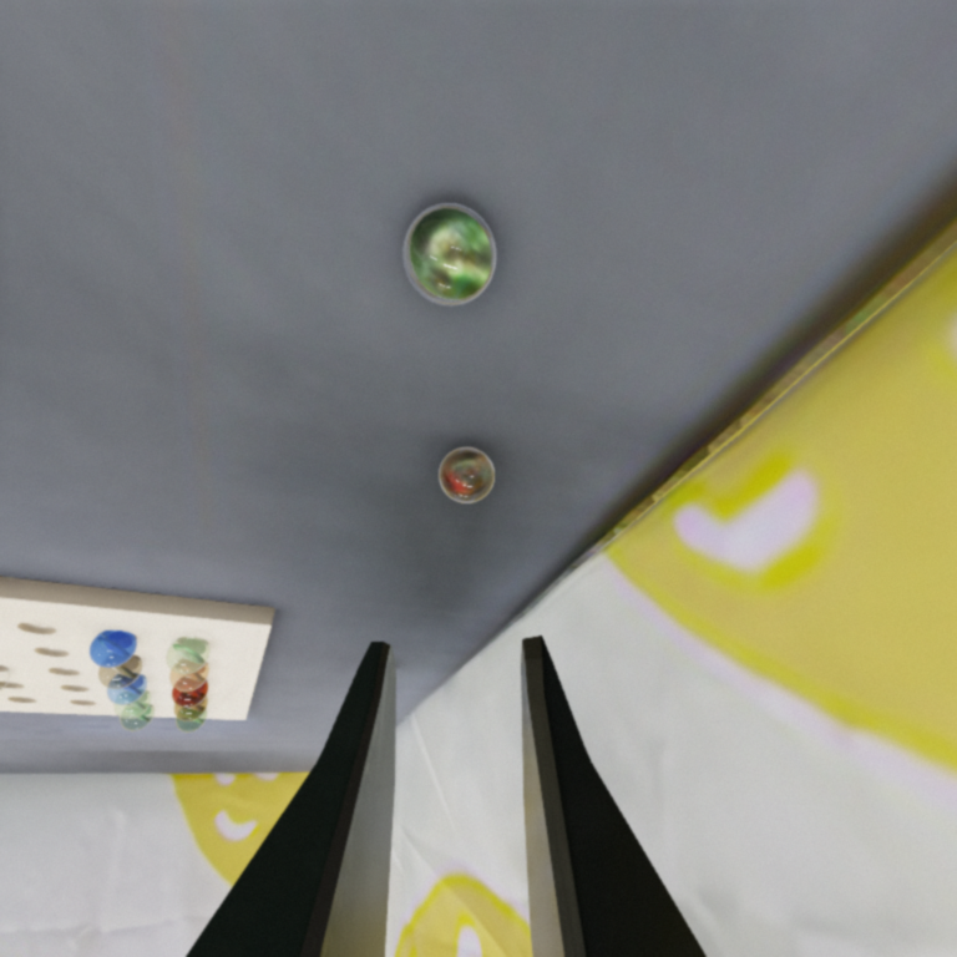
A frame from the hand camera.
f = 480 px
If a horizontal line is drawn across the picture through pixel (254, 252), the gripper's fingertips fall below it.
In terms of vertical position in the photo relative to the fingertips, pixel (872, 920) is further down.
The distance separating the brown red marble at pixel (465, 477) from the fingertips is 0.047 m.
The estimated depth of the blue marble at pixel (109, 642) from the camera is 0.170 m.
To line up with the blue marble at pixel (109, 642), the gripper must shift left.
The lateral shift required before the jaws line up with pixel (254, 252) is 0.033 m left.
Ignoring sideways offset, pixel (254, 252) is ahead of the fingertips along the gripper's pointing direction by 0.014 m.
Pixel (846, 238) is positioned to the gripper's right.
